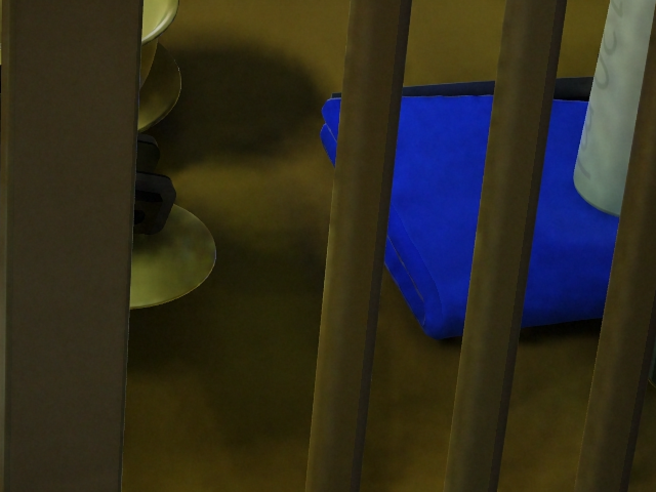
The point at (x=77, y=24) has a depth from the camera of 83.4 cm.
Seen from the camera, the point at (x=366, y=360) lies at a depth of 94.5 cm.
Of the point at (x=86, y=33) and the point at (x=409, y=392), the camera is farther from the point at (x=409, y=392).
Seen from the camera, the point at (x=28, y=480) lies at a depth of 93.6 cm.
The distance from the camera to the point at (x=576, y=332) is 113.2 cm.
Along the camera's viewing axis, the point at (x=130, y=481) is 105.0 cm out.
